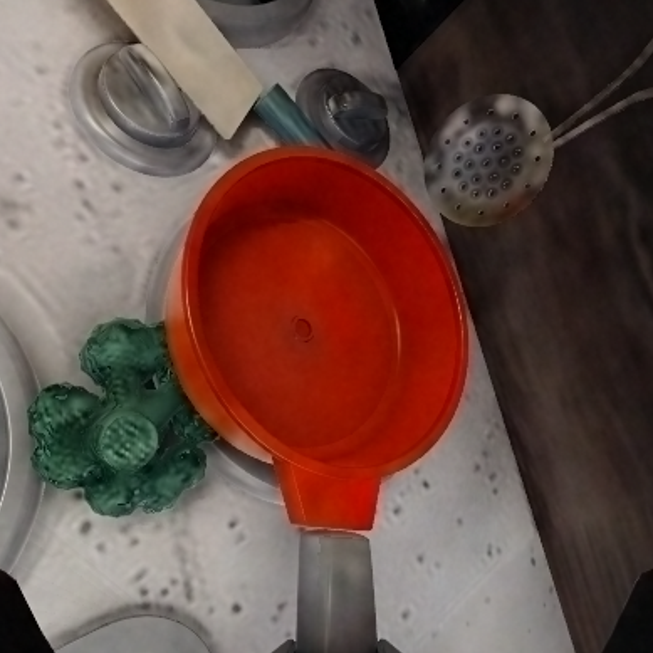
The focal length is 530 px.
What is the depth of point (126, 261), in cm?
18.8
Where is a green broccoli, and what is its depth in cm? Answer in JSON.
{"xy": [84, 428], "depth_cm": 14.2}
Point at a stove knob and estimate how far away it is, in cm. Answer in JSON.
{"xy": [155, 125], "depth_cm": 19.2}
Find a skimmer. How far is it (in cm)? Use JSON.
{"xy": [544, 138], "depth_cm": 17.6}
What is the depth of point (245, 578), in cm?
18.8
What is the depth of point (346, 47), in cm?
27.4
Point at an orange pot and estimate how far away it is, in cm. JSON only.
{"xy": [373, 373], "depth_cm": 17.3}
